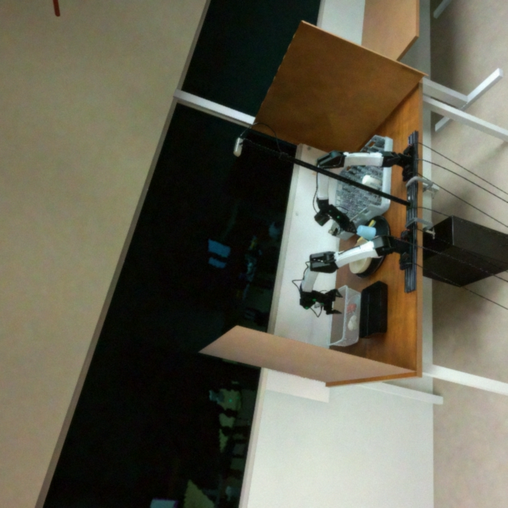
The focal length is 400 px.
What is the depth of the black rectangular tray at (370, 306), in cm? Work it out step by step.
Actual size: about 27.6 cm
Edge pixels: (373, 283), (373, 337)
Size in the image = 337 - 283 = 54 px
Distance from the camera = focal length * actual size / size in the image = 400 * 27.6 / 54 = 204.4 cm
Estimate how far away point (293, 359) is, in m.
1.872
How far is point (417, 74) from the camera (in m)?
2.248
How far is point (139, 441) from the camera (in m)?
2.009
